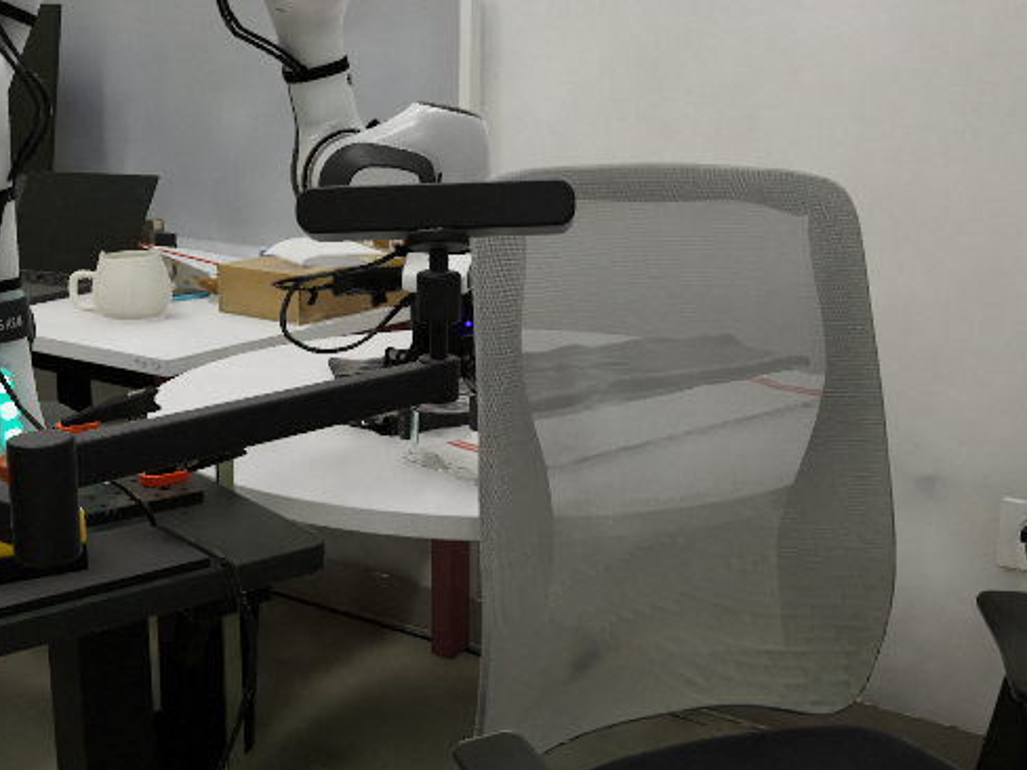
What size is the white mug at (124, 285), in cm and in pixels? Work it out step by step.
True span ≈ 16.4 cm
Edges: (69, 292), (170, 280)
Span in the image = √((170 − 69)² + (292 − 280)²) = 102 px
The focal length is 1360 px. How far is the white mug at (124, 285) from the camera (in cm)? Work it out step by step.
Distance = focal length × true span / span in the image = 1360 × 16.4 / 102 = 218.7 cm
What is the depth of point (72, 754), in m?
1.353
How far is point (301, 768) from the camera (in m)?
2.281
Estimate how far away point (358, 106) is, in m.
2.600
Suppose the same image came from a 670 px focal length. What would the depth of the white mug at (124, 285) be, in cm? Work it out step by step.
Distance = focal length × true span / span in the image = 670 × 16.4 / 102 = 107.7 cm
